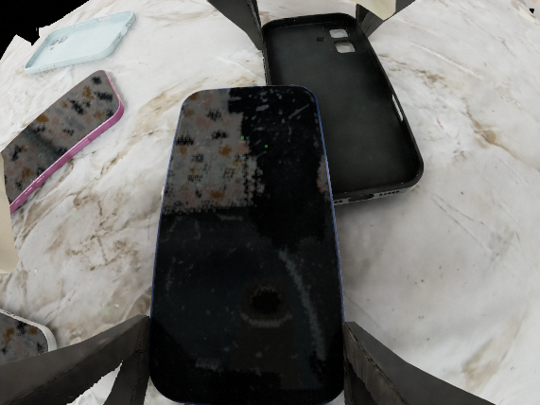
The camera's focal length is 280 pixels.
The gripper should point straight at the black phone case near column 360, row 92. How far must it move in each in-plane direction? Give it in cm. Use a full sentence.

The lateral and vertical move bringing the gripper in line with the black phone case near column 360, row 92 is 6.3 centimetres right and 8.9 centimetres up.

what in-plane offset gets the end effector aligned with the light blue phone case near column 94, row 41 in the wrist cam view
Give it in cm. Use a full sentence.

The sideways and vertical offset from the gripper's axis to the light blue phone case near column 94, row 41 is 18.4 centimetres left and 16.4 centimetres up.

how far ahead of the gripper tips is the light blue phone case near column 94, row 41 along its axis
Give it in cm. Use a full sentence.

The axial distance from the jaws to the light blue phone case near column 94, row 41 is 18.7 centimetres.

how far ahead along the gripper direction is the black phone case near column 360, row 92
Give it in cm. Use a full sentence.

The along-axis distance from the fingertips to the black phone case near column 360, row 92 works out to 9.7 centimetres.

